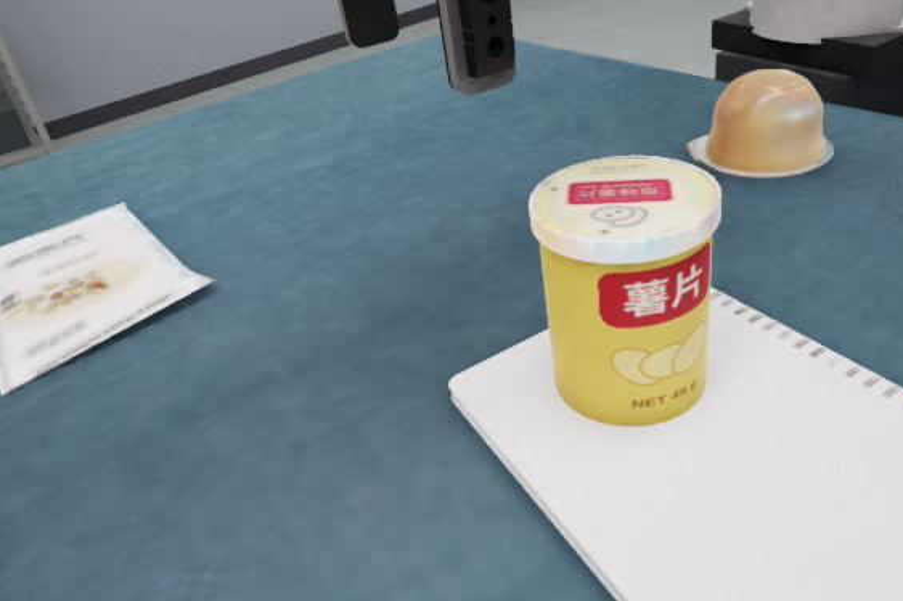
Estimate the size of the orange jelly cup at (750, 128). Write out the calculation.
Actual size ~ 9.5 cm
Edges: (686, 144), (822, 111)
Size in the image = sqrt((822 - 686)**2 + (144 - 111)**2) = 140 px
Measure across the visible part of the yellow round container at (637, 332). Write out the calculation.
Actual size ~ 6.2 cm
Edges: (549, 336), (708, 329)
Size in the image = sqrt((708 - 549)**2 + (336 - 329)**2) = 159 px
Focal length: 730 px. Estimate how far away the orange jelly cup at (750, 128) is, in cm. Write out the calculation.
Distance from the camera = focal length * actual size / size in the image = 730 * 9.5 / 140 = 49.5 cm
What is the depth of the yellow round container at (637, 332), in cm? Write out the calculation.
Distance from the camera = focal length * actual size / size in the image = 730 * 6.2 / 159 = 28.5 cm
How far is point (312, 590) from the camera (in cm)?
25.8
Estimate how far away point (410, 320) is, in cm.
39.2
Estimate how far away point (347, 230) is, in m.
0.492
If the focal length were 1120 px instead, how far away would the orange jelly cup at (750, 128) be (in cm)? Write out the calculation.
Distance from the camera = focal length * actual size / size in the image = 1120 * 9.5 / 140 = 76.0 cm
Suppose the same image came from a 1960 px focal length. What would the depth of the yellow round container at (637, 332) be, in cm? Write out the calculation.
Distance from the camera = focal length * actual size / size in the image = 1960 * 6.2 / 159 = 76.4 cm
